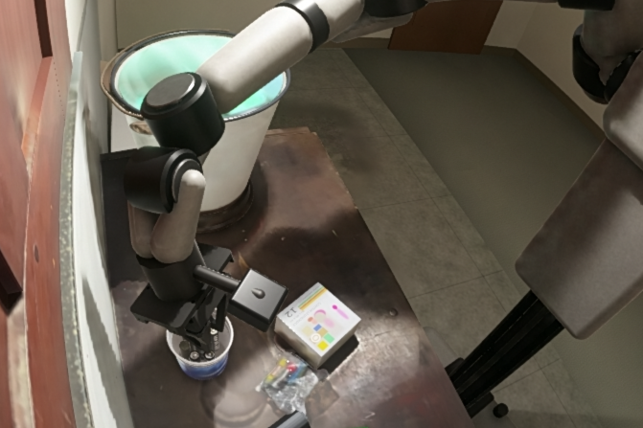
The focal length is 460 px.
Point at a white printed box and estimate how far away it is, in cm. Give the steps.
Pixel: (320, 328)
Edges: (288, 352), (339, 300)
Size in the image = sqrt((339 - 288)^2 + (352 - 300)^2) = 73 px
Real size ≈ 10.1 cm
Distance = focal length * real size / size in the image = 460 * 10.1 / 73 = 63.6 cm
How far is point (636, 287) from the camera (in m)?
0.518
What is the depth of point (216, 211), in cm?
69.4
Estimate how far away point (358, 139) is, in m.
2.220
